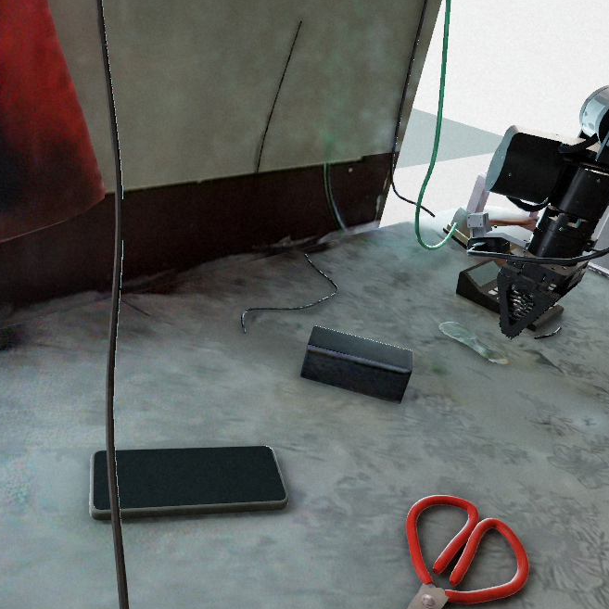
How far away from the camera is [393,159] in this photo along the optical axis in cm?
120.5

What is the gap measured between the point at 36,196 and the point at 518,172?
0.51 metres

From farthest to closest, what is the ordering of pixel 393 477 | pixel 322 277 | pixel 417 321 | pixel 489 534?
pixel 322 277 > pixel 417 321 > pixel 393 477 > pixel 489 534

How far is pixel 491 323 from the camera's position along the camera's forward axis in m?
0.96

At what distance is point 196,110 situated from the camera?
0.81m

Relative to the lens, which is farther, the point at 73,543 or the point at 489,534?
the point at 489,534

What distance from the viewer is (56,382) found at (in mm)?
633

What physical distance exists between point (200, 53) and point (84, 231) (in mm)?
273

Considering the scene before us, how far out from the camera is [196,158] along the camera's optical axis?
84.5 centimetres

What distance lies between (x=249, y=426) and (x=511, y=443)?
301 mm

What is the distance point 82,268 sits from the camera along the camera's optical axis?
0.78 m

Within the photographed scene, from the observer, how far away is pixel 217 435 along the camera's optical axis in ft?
2.02

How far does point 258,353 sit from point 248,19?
44.3 centimetres

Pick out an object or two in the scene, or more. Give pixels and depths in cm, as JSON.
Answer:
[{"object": "green hose", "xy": [441, 88], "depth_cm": 86.2}, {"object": "smartphone", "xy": [247, 487], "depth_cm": 54.5}, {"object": "small black box", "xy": [354, 372], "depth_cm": 71.7}]

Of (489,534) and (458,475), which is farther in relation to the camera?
(458,475)

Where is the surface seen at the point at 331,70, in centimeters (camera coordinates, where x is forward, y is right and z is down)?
(96.9, 4.0, -36.8)

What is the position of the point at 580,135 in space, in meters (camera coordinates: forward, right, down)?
(0.704, 0.302, -0.185)

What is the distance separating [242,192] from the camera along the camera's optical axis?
944 millimetres
